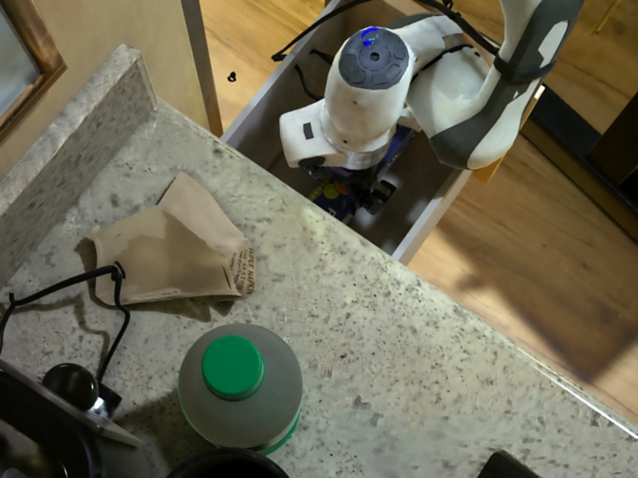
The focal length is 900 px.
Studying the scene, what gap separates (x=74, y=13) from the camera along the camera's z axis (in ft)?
2.203

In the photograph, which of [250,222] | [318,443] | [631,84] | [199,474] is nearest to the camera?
[199,474]

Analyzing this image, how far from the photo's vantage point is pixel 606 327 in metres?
1.686

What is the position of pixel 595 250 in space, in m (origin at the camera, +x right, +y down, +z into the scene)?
(0.530, 0.022, 1.728)

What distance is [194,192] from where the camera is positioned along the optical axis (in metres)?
0.822

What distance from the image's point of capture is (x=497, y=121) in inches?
36.31

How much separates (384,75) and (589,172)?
897 mm

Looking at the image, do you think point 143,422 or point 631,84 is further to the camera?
point 631,84

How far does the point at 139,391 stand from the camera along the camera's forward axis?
30.87 inches

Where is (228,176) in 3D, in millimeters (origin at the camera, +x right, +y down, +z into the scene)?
(-85, -59, 841)

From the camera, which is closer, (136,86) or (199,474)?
(199,474)

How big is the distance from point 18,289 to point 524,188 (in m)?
1.173

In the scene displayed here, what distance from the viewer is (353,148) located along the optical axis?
101.0 centimetres

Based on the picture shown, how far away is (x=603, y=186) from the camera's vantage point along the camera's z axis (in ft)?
5.511

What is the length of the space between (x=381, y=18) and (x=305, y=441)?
0.574 metres

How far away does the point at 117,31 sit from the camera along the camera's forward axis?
747 mm

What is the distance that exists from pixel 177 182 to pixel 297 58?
13.34 inches
